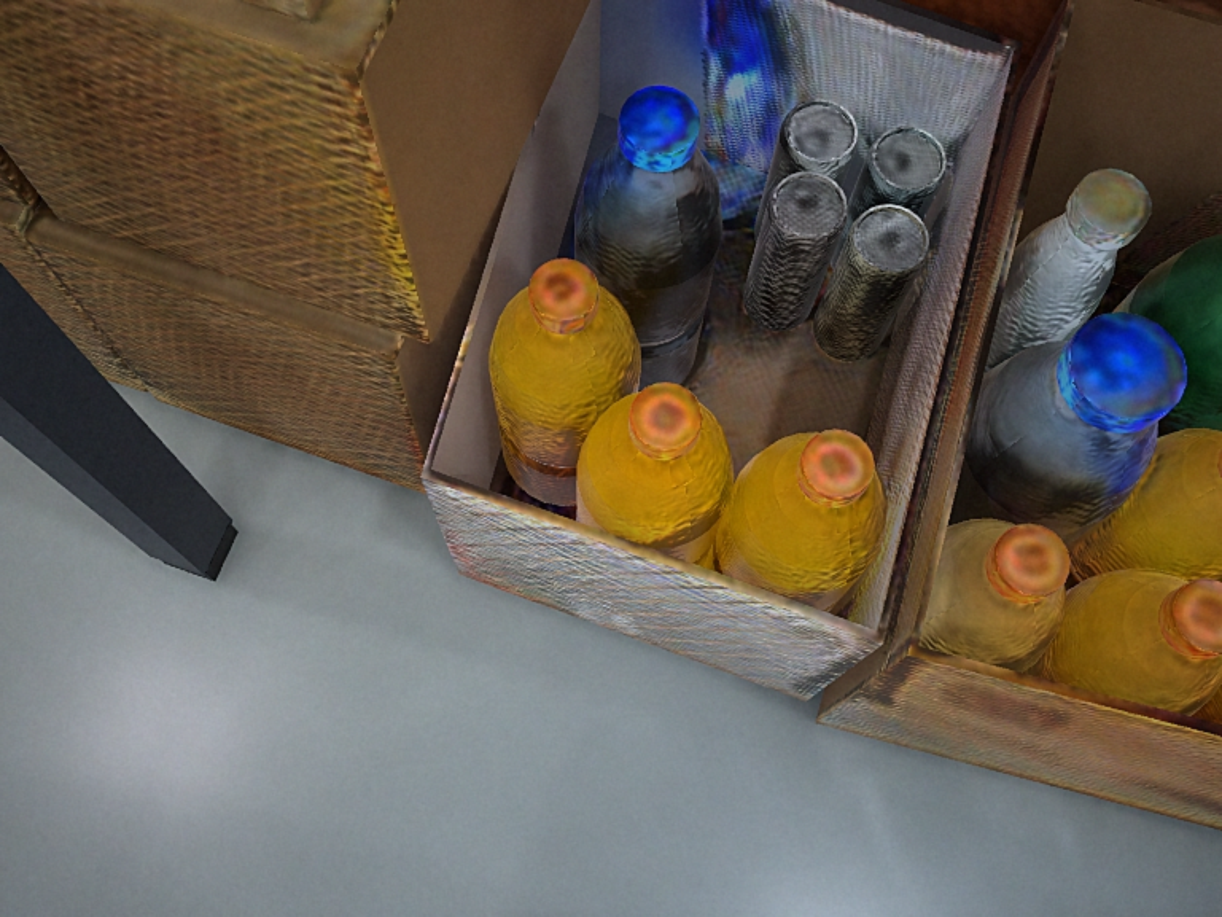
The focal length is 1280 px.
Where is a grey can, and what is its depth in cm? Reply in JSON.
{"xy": [872, 300], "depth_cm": 83.6}
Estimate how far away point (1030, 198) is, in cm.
90.6
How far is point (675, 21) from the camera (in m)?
0.865
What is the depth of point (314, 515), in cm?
89.2
